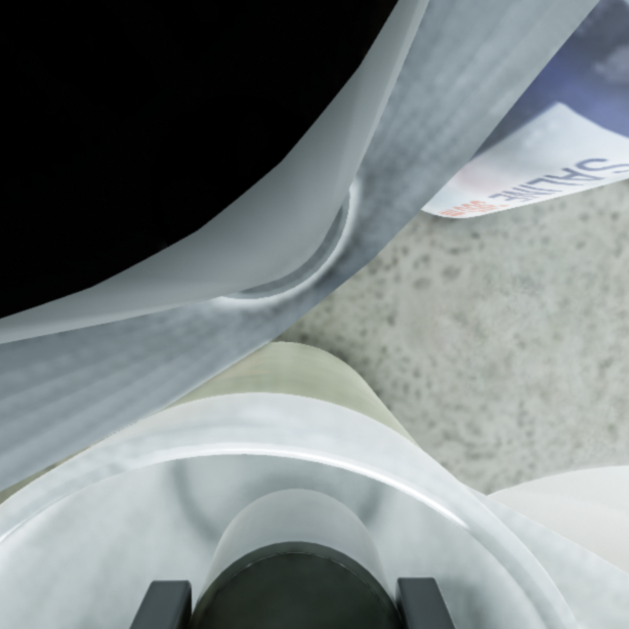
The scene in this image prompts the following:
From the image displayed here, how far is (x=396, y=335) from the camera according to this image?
0.168m

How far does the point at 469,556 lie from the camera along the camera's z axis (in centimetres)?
8.5

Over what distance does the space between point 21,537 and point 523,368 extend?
15.9cm

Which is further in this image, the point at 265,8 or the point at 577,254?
the point at 577,254

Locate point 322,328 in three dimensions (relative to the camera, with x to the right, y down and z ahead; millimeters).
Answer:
(3, 5, 167)

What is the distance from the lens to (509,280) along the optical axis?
6.55 inches

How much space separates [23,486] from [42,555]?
113 mm

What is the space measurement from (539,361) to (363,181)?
0.333 feet

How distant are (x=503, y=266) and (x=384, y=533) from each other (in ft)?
0.325

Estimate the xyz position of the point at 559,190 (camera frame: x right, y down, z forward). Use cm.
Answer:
(5.0, -2.6, 9.4)

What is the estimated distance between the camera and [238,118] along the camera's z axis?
0.495 feet

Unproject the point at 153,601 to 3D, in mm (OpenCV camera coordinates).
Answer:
(-27, 49, 78)

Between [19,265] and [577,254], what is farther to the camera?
[577,254]

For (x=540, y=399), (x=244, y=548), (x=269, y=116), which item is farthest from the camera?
(x=540, y=399)

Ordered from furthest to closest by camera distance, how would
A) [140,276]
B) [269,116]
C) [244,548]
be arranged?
[269,116] → [244,548] → [140,276]

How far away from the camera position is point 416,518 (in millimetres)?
122

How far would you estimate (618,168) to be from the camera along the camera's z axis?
7.4cm

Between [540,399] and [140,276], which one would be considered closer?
[140,276]

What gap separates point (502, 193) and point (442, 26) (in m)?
0.064

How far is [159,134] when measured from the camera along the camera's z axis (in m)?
0.145

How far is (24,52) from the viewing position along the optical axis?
0.079 meters

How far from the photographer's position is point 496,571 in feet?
0.238

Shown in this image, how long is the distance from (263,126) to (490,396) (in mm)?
126
